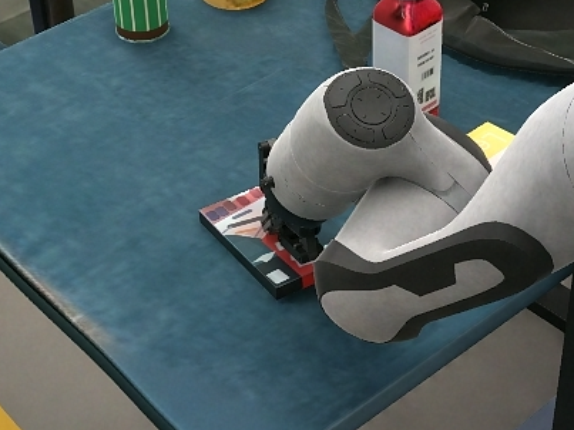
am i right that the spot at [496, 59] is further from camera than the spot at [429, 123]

Yes.

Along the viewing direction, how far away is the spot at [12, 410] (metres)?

2.30 metres.

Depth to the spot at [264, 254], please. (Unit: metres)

1.38 metres.

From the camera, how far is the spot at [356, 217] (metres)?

1.12 metres.

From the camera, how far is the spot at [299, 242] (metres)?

1.32 metres.

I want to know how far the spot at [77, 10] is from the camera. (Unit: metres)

3.28 metres.

